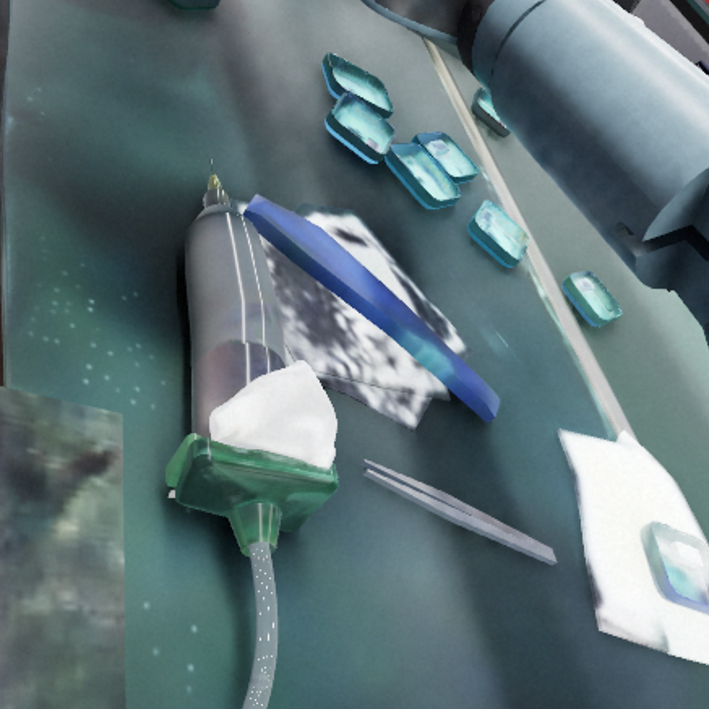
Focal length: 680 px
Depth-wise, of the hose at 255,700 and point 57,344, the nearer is the hose at 255,700.
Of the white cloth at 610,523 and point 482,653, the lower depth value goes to point 482,653.
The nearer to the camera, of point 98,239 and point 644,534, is point 98,239.
